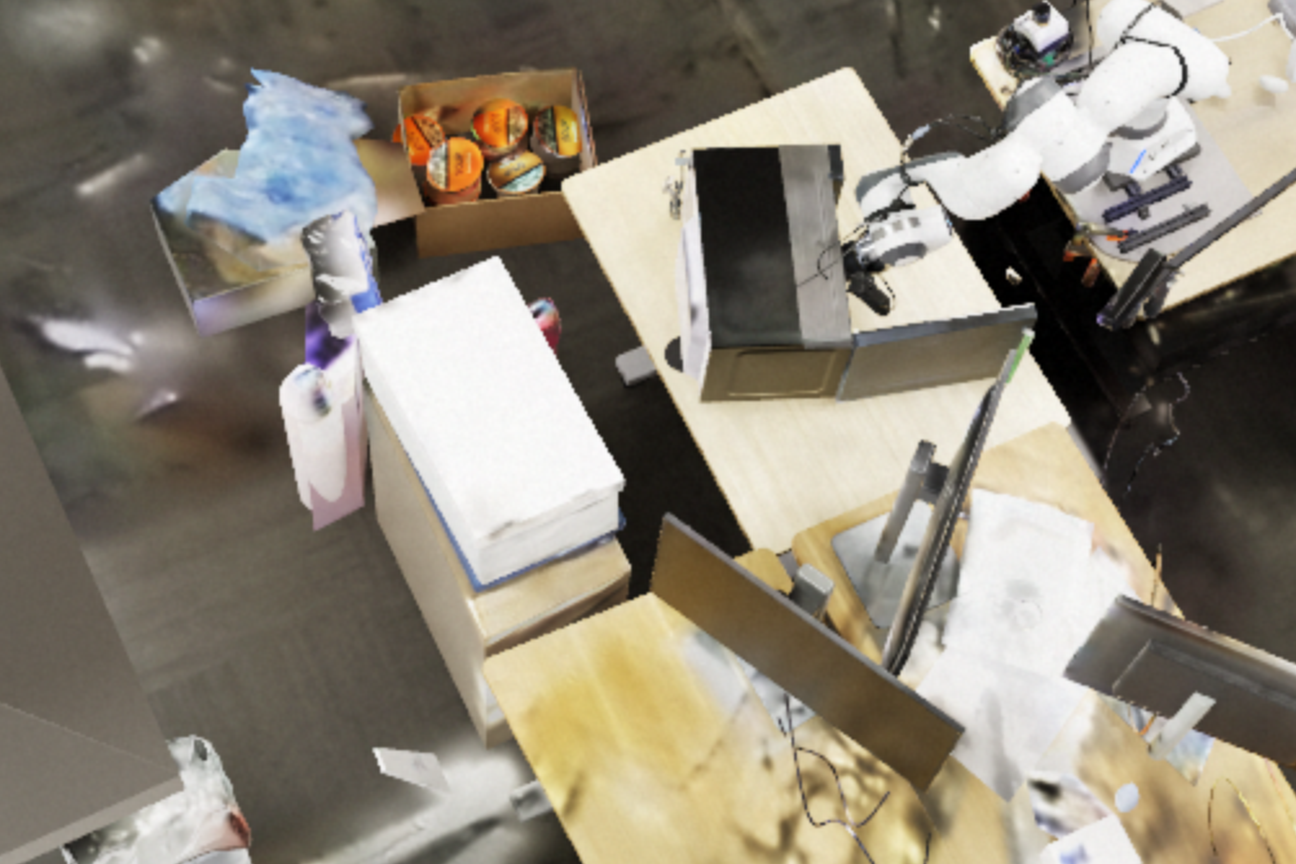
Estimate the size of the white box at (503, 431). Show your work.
Real size ~ 50.9 cm
Opposite edges: (422, 287), (553, 519)
Size in pixels = sqrt((553 - 422)**2 + (519 - 287)**2) = 266 px
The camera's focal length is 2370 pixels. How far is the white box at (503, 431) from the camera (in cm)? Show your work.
Depth = focal length * real size / size in pixels = 2370 * 50.9 / 266 = 453.5 cm
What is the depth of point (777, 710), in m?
4.298
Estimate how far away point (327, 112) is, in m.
5.405
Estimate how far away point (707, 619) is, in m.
4.203
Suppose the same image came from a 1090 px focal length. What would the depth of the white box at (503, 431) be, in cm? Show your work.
Depth = focal length * real size / size in pixels = 1090 * 50.9 / 266 = 208.6 cm
